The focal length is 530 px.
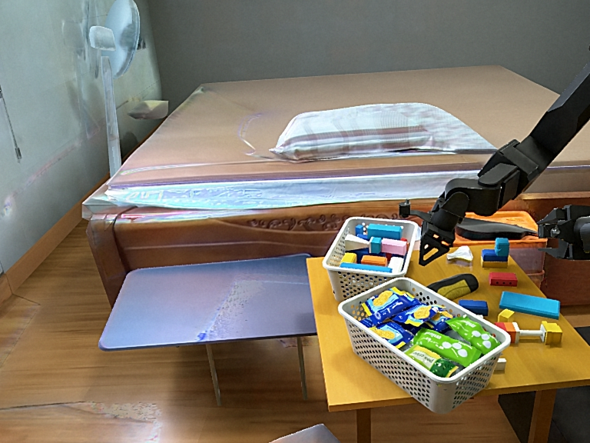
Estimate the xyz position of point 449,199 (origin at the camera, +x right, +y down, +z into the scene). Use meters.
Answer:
(0.331, -0.047, 1.143)

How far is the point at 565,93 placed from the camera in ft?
4.05

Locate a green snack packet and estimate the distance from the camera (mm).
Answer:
[457, 353], 994 mm

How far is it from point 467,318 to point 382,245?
38.3 cm

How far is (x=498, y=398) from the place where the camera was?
63.83 inches

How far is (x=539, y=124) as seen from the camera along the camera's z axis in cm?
129.8

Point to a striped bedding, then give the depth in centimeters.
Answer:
(371, 134), 201.7 centimeters

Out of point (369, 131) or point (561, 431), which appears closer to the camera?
point (561, 431)

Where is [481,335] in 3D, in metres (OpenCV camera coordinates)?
(0.362, 0.221, 1.033)

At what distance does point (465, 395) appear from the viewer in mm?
1007

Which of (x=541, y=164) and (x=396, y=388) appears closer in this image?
(x=396, y=388)

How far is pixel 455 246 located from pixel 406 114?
0.68 metres

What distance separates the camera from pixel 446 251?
1.18m

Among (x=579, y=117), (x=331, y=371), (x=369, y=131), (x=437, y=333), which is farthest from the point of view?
(x=369, y=131)

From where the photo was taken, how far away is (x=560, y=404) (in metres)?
1.33

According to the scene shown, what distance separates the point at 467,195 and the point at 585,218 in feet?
0.79

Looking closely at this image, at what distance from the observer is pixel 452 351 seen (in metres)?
1.00

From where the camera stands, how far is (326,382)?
1089 mm

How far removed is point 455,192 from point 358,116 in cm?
104.0
